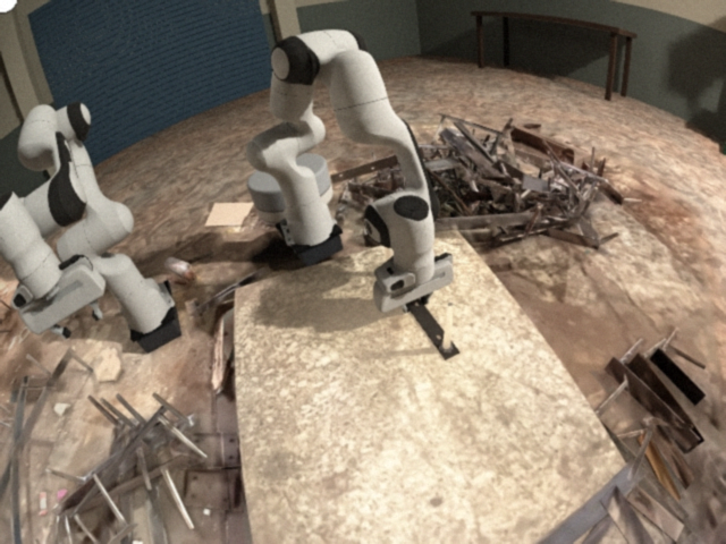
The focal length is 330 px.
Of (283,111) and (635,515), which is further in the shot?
(283,111)

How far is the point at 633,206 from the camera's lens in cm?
109.2

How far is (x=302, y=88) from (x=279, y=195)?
1.865 feet

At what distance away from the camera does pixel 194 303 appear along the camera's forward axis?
3.238ft

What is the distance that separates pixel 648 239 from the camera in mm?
933

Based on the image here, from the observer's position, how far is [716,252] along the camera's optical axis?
0.823 meters

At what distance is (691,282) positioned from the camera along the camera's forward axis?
29.64 inches

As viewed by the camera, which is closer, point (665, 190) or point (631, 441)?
point (631, 441)

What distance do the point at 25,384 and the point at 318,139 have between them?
4.285ft

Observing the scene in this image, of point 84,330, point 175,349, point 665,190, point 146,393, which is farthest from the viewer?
point 665,190

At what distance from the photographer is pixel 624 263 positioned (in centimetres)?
87.2

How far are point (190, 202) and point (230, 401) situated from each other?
1307 millimetres

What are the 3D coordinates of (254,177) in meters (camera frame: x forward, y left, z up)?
(1.319, 0.461, 0.403)

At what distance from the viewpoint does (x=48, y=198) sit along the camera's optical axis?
0.379 m

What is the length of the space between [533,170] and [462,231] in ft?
2.170

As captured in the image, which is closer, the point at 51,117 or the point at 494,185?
the point at 51,117

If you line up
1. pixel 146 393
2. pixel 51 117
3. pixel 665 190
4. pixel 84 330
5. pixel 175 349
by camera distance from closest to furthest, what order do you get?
pixel 51 117 < pixel 146 393 < pixel 175 349 < pixel 84 330 < pixel 665 190

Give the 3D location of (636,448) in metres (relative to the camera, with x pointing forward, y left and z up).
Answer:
(0.484, -0.611, -0.394)

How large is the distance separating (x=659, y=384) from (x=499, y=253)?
637mm

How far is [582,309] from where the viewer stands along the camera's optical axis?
790mm

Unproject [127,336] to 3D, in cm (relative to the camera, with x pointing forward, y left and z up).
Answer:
(95.9, 83.8, -22.8)

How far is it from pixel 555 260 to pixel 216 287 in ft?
3.759

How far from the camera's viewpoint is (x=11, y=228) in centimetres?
30.3
